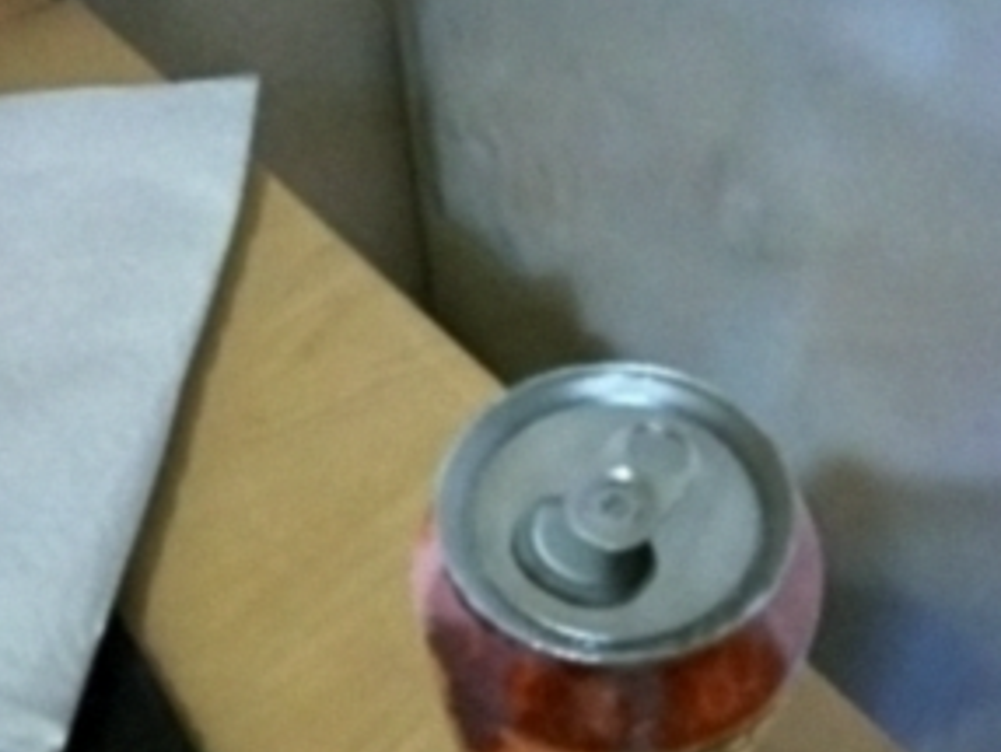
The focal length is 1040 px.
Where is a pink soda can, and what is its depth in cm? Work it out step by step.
Position in the image: (582, 701)
Endpoints: (413, 588), (779, 708)
Apparent span = √((779 − 413)² + (708 − 588)²) = 385 px
Physical span ≈ 5.7 cm
Distance from the camera = focal length × physical span / apparent span = 1040 × 5.7 / 385 = 15.4 cm
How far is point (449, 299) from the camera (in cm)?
116.0
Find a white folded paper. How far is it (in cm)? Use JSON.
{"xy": [1, 278], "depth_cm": 35.5}
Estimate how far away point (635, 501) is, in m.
0.156
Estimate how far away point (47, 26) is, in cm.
48.5
